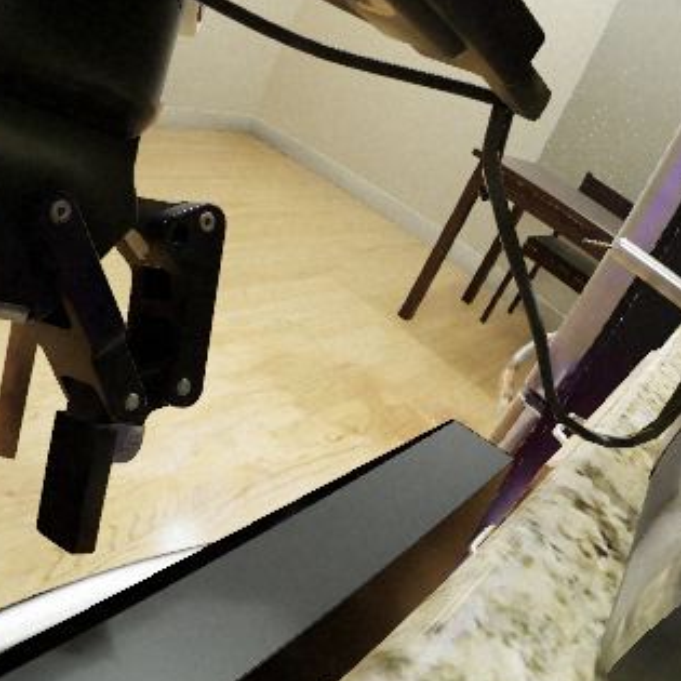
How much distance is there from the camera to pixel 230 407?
1885 millimetres

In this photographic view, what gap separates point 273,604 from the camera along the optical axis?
0.802ft

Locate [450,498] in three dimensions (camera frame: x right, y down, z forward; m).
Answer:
(0.056, 0.077, 0.354)

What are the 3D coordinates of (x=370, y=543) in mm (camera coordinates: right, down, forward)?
(14, 84, 297)

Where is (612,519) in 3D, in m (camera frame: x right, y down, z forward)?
(0.122, 0.074, 0.302)

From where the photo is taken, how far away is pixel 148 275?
0.700 feet

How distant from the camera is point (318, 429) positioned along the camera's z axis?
1.99 meters

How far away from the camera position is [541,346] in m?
0.28

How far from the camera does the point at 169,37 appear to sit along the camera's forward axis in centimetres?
16.1

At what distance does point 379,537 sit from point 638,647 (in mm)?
138

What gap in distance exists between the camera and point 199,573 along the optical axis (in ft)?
0.80

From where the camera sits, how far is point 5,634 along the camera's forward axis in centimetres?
24.1

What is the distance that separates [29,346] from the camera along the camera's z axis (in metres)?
0.40

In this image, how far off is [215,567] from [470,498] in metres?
0.16
